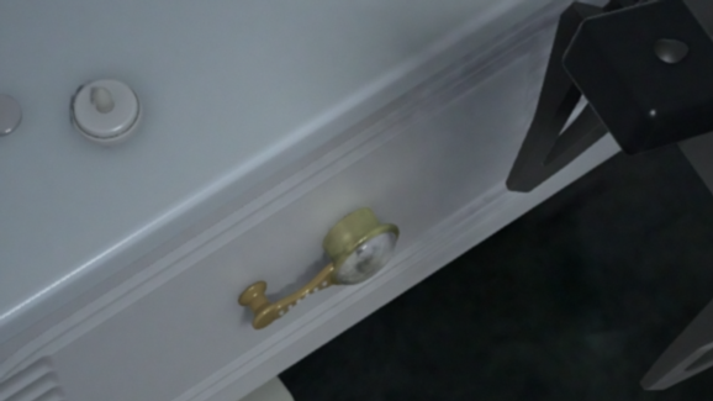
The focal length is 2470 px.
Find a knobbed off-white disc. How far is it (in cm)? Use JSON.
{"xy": [112, 124], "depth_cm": 104.3}
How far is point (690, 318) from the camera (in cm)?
151.6
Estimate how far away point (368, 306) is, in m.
1.35
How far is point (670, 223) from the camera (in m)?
1.54
